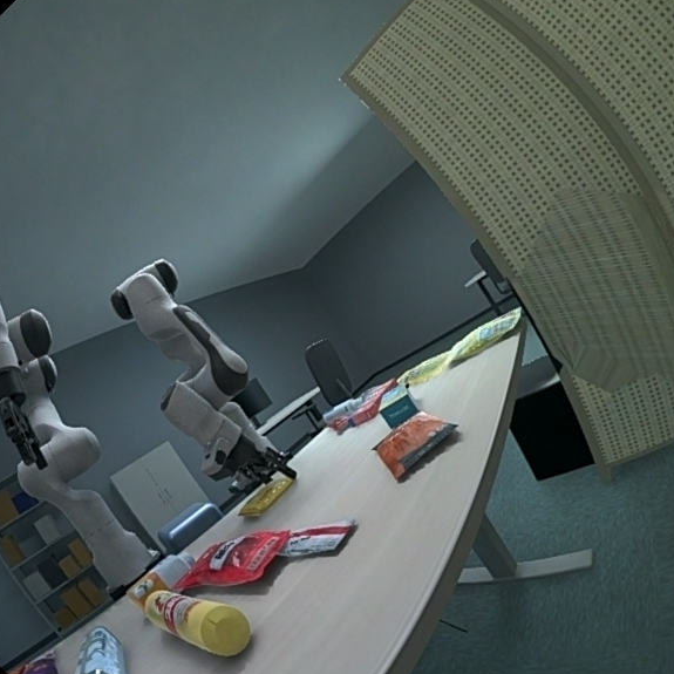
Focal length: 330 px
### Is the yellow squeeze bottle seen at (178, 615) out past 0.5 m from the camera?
no

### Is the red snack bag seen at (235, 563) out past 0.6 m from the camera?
no

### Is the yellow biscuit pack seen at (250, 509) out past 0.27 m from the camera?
yes

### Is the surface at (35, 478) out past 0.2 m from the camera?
yes

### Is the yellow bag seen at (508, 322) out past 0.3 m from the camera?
yes

